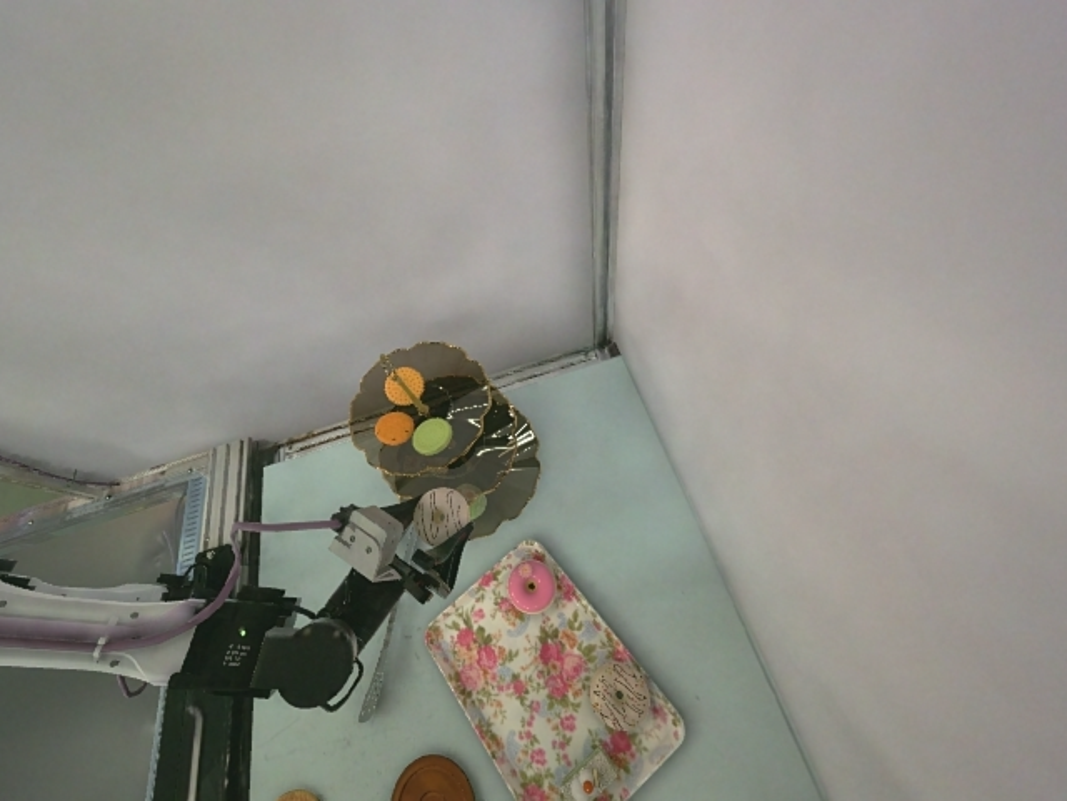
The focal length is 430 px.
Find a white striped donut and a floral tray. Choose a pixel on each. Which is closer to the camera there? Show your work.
White striped donut: pixel (450, 504), depth: about 50.2 cm
Floral tray: pixel (502, 681), depth: about 58.0 cm
Comparison: 50.2 < 58.0
Closer: white striped donut
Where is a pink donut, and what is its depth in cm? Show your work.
Position in the image: (519, 576)
Edge pixels: (506, 586), (556, 586)
Apparent size = 556 - 506 = 50 px
Physical size: about 7.0 cm
Depth = focal length * physical size / apparent size = 430 * 7.0 / 50 = 60.2 cm
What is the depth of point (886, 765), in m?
0.334
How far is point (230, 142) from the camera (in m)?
0.407
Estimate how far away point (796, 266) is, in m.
0.258
